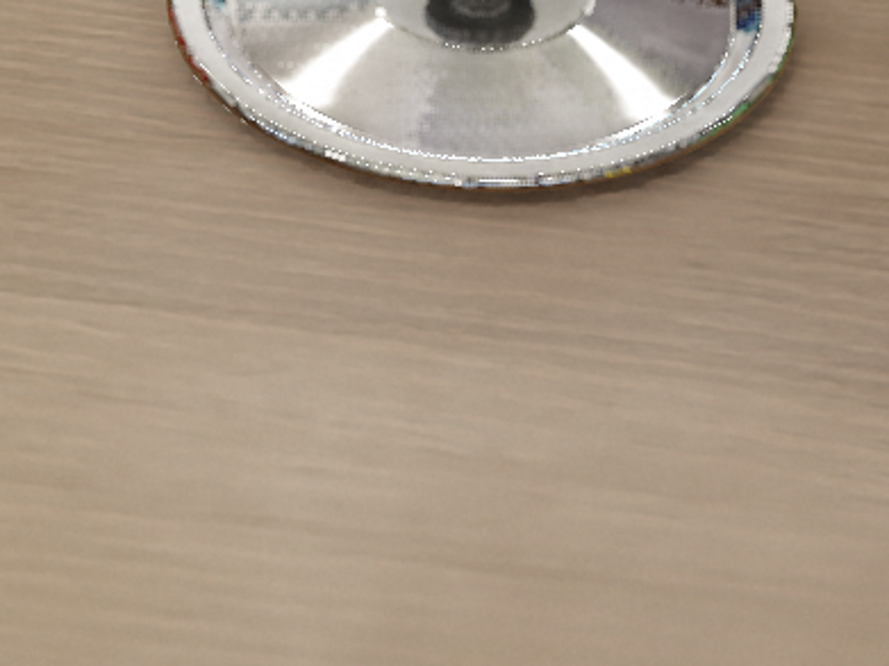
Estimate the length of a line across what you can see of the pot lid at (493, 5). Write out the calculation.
True span: about 9.8 cm
Opposite edges: (166, 5), (795, 5)
Span in the image = 795 - 166 = 629 px
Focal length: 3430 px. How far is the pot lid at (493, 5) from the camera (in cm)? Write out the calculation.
Depth = focal length * true span / span in the image = 3430 * 9.8 / 629 = 53.4 cm
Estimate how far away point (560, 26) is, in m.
0.529
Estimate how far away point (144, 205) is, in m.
0.501
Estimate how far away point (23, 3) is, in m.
0.542
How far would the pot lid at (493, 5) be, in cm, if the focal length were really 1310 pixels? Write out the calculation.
Depth = focal length * true span / span in the image = 1310 * 9.8 / 629 = 20.4 cm
